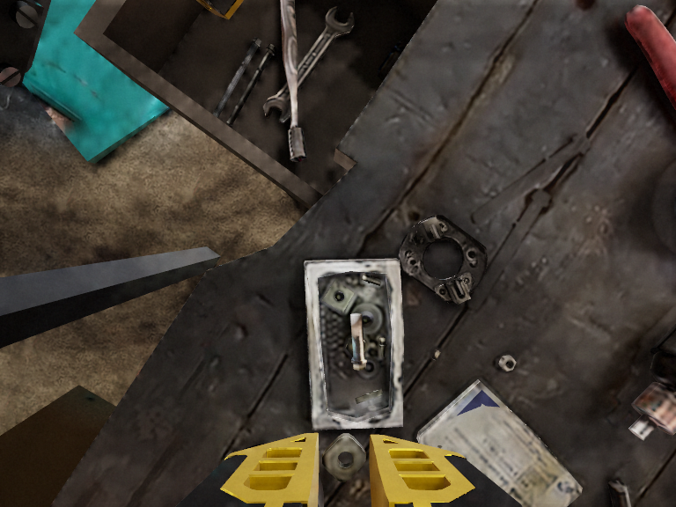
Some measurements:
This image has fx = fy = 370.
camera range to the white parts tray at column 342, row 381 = 19.3 cm
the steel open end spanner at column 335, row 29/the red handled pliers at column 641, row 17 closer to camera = The red handled pliers
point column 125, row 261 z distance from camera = 53.1 cm
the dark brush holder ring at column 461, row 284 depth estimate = 19.0 cm
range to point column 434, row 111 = 19.2 cm
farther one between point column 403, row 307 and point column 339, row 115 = Point column 339, row 115
